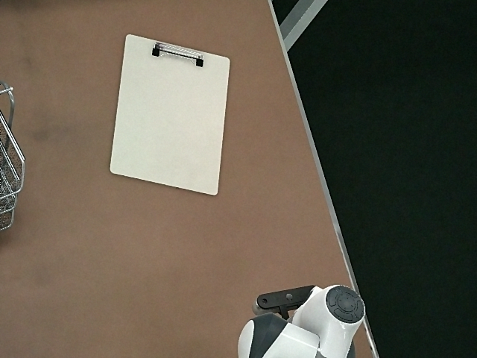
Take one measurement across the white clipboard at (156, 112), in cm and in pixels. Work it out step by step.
Actual size ≈ 22.1 cm
Edge pixels: (117, 108), (224, 121)
Apparent size = sqrt((224 - 117)^2 + (121 - 108)^2) = 108 px
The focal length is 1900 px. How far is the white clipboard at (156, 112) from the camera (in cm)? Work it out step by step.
Distance from the camera = focal length * actual size / apparent size = 1900 * 22.1 / 108 = 388.8 cm
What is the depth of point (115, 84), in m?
3.748
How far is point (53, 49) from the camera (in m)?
3.733
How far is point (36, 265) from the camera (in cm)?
354.4
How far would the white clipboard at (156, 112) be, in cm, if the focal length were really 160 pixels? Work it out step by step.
Distance from the camera = focal length * actual size / apparent size = 160 * 22.1 / 108 = 32.7 cm
